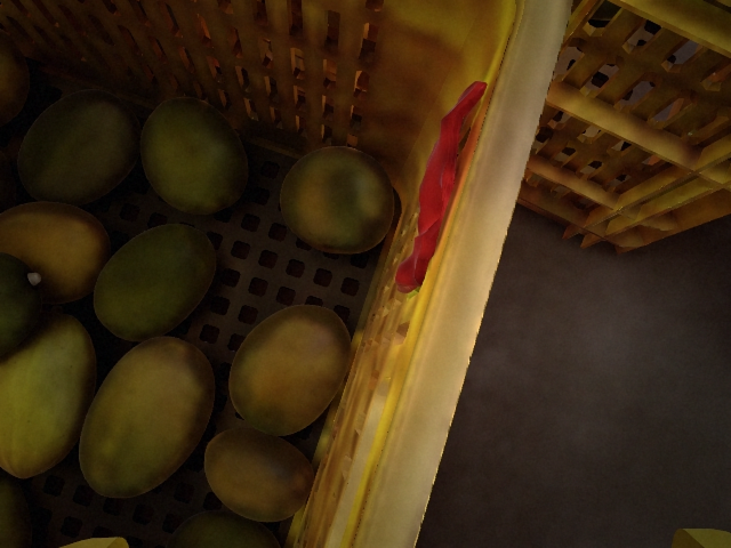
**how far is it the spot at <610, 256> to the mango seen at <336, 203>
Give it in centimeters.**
20 centimeters

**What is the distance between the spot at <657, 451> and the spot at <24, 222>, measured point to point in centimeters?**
42 centimeters

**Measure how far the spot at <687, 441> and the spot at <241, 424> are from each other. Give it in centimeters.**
29 centimeters

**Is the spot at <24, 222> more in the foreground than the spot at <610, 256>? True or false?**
true

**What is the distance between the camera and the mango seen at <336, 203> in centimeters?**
35 centimeters

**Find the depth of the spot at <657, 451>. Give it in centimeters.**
42 centimeters

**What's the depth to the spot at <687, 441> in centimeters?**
42 centimeters

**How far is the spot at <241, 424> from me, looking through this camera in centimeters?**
39 centimeters

